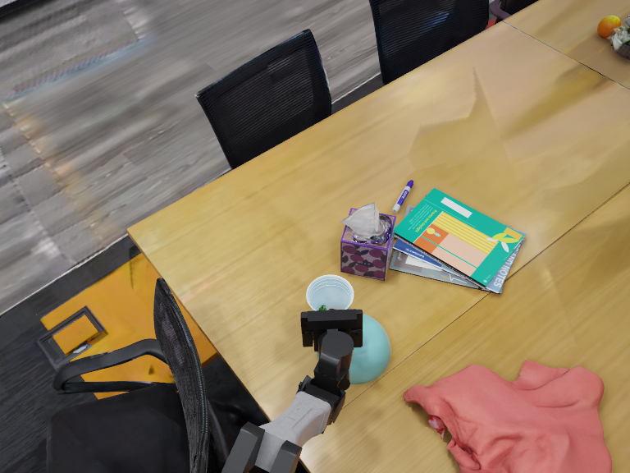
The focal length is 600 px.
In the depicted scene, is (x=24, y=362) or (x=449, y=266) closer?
(x=449, y=266)

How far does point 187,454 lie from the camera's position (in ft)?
4.897

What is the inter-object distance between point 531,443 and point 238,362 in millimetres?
638

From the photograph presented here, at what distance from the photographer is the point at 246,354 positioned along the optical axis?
4.495ft

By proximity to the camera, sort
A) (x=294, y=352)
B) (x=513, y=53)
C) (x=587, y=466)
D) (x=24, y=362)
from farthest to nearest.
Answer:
(x=24, y=362) → (x=513, y=53) → (x=294, y=352) → (x=587, y=466)

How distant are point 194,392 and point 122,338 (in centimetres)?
118.2

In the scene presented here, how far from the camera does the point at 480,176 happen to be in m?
1.687

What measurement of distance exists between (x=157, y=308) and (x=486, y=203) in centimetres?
90.6

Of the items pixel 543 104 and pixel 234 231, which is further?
pixel 543 104

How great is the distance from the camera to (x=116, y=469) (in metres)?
1.486

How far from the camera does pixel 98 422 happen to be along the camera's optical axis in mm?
1556

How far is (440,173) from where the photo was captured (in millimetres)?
1698

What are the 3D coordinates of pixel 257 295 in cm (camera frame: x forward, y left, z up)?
(146.8, 14.2, -14.5)

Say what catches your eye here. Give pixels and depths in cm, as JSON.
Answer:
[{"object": "salmon red sweatshirt", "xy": [553, 426], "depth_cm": 115.3}, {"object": "blue grey booklet", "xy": [400, 245], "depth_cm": 153.0}, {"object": "purple tissue box", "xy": [367, 255], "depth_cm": 141.5}, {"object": "green yellow booklet", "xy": [467, 248], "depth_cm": 150.7}, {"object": "black mesh chair", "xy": [143, 422], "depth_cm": 155.2}, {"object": "orange fruit", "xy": [606, 25], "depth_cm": 202.1}]

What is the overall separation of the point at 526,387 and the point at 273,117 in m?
1.121

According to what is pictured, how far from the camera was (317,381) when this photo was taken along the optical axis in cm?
107.6

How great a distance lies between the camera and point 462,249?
1506 mm

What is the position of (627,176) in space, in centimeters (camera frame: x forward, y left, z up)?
(166.5, -87.5, 16.6)
